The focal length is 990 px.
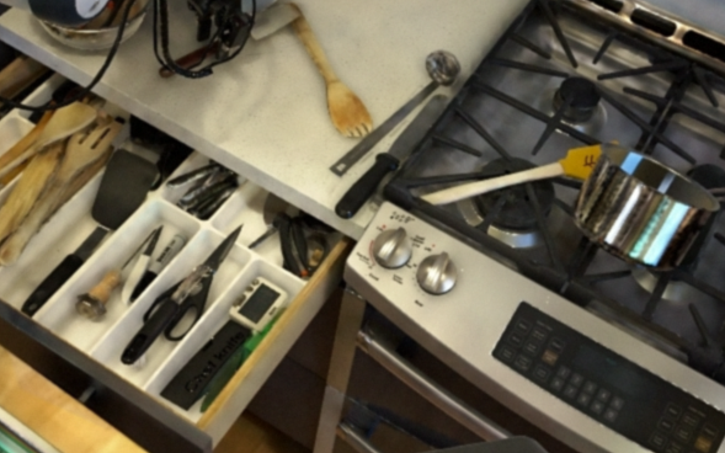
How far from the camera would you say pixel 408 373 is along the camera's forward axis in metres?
1.396

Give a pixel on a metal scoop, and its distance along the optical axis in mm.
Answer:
[444,70], 1557 mm

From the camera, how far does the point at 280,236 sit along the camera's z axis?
148.7cm

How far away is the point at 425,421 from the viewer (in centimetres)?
157.0

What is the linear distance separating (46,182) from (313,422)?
747mm

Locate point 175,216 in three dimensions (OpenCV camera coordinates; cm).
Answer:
(-28.4, -1.6, 149.7)

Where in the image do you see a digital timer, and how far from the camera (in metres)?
(268, 298), 1.445 metres

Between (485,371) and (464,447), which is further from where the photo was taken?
(485,371)

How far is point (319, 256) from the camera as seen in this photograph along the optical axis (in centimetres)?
150.7

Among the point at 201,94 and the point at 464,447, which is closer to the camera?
the point at 464,447

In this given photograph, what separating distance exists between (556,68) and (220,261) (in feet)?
2.142

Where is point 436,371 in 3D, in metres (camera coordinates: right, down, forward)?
(0.107, 0.210, 1.444)

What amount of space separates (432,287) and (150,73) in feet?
1.822

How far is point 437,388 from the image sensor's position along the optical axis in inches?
54.46

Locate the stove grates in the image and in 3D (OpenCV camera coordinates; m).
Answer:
(399, 195), at (0.051, -0.043, 1.361)

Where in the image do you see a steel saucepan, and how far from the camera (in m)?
(646,203), 1.231 m

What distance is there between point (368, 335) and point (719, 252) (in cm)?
52.9

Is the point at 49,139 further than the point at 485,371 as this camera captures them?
Yes

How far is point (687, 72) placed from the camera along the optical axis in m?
1.615

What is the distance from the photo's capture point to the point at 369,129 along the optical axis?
1.470 metres

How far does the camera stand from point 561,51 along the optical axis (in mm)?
1660

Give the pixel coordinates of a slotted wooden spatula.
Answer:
(9, 255)
